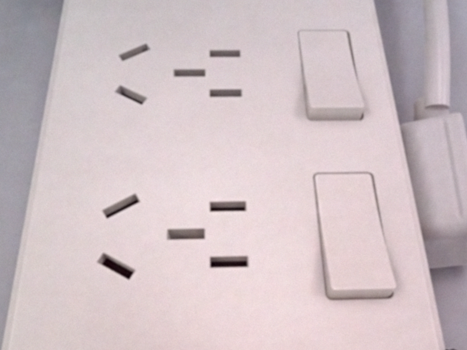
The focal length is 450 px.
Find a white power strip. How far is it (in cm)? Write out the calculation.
Pixel: (192, 151)
Opposite edges: (23, 222), (416, 207)
Apparent span = √((416 - 23)² + (222 - 207)²) = 393 px
Actual span ≈ 8.5 cm
Depth = focal length × actual span / apparent span = 450 × 8.5 / 393 = 9.7 cm
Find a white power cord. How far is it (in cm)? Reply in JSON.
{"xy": [439, 58], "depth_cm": 13.4}
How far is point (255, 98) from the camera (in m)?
0.11
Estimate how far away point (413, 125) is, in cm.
12.2
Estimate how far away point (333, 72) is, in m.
0.11
